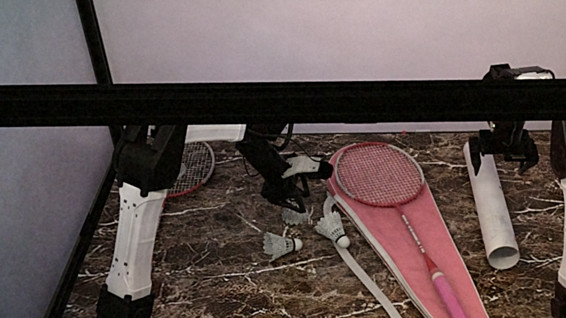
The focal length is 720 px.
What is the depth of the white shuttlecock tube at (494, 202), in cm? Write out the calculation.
Actual size ≈ 6.5 cm
Edges: (476, 207), (505, 200)
Size in the image = √((505 − 476)² + (207 − 200)²) = 30 px
Depth = focal length × actual size / size in the image = 720 × 6.5 / 30 = 156.0 cm
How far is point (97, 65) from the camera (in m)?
1.777
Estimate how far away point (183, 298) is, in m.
1.444
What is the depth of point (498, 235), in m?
1.487
